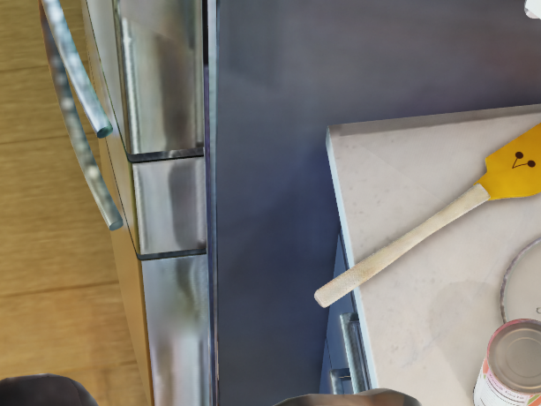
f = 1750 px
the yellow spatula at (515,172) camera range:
6.0 ft
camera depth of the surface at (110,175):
7.3 ft
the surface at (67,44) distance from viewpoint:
6.6 ft
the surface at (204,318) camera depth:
7.5 ft
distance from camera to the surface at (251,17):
5.4 ft
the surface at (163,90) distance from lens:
5.8 ft
